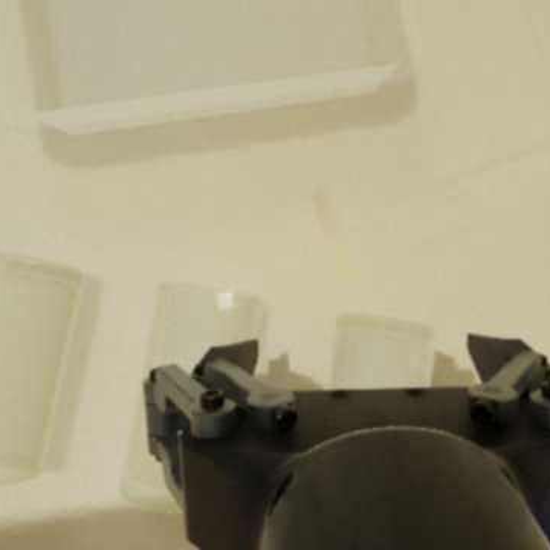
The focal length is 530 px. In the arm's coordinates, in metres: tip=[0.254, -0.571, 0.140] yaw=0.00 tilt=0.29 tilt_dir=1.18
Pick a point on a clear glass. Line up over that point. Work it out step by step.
Clear glass: pixel (12, 317)
Spot straight below the gripper: (342, 337)
Gap right in the image ≈ -0.172 m
Gap up in the image ≈ 0.016 m
Image right, in the arm's axes = (cos(yaw), sin(yaw)) = (cos(0.00), sin(0.00)) = (1.000, 0.000)
Image up, in the arm's axes = (-sin(yaw), cos(yaw)) = (0.000, 1.000)
Move = gap right * image right + gap up * image up = -0.172 * (1.000, 0.000) + 0.016 * (0.000, 1.000) = (-0.172, 0.016) m
Target = tip + move = (0.254, -0.571) + (-0.172, 0.016) = (0.082, -0.555) m
Length of the move = sqrt((-0.172)^2 + 0.016^2) = 0.173 m
Already lined up (within 0.02 m)? 0.173 >= 0.02, so no
